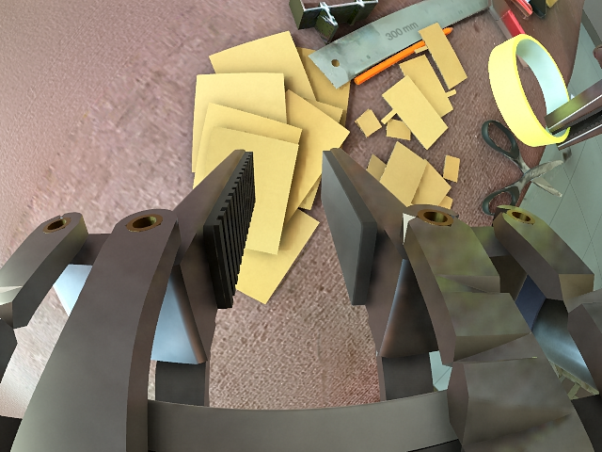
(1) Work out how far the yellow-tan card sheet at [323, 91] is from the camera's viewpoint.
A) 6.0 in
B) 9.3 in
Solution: B) 9.3 in
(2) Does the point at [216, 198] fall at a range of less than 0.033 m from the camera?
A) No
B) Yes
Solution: A) No
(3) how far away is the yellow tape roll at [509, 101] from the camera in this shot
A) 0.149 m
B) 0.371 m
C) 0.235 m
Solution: A) 0.149 m
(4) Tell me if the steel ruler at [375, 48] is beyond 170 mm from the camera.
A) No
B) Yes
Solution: B) Yes
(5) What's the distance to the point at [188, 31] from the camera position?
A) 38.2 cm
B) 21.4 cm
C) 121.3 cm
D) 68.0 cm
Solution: B) 21.4 cm
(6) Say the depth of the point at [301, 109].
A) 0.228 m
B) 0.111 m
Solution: A) 0.228 m
